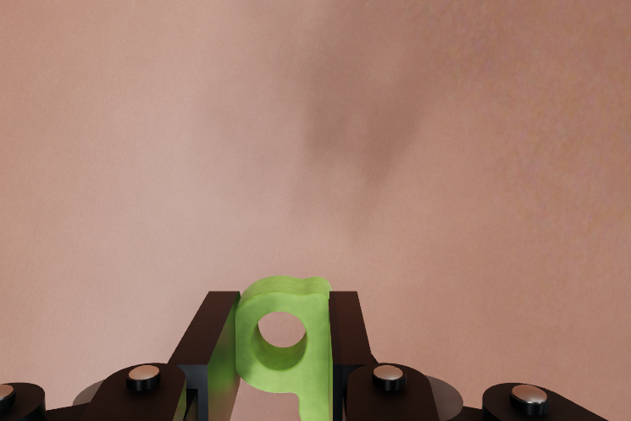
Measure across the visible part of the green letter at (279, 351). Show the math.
True span ≈ 2.0 cm
Edge pixels: (235, 351), (327, 353)
Span in pixels = √((327 - 235)² + (353 - 351)²) = 92 px
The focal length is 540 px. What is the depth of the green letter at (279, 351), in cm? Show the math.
Depth = focal length · true span / span in pixels = 540 · 2.0 / 92 = 11.7 cm
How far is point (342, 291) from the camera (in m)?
0.120
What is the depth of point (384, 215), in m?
0.200
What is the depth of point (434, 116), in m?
0.196
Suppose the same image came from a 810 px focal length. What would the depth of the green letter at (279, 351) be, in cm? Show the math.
Depth = focal length · true span / span in pixels = 810 · 2.0 / 92 = 17.6 cm
